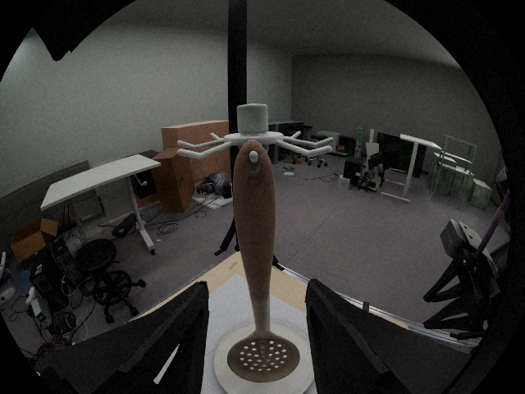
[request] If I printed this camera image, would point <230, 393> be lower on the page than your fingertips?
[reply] yes
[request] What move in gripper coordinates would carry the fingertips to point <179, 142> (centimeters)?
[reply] left: 5.6 centimeters, up: 6.8 centimeters, forward: 6.8 centimeters
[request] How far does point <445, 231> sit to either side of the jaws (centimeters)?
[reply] right: 20.2 centimeters
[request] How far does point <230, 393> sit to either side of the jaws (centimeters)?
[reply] left: 5.6 centimeters
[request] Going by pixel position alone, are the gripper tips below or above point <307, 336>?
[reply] above
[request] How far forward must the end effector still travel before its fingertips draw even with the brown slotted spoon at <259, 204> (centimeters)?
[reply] about 2.6 centimeters
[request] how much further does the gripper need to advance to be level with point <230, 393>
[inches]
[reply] about 1.4 inches
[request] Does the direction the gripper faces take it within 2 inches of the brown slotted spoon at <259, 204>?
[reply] yes
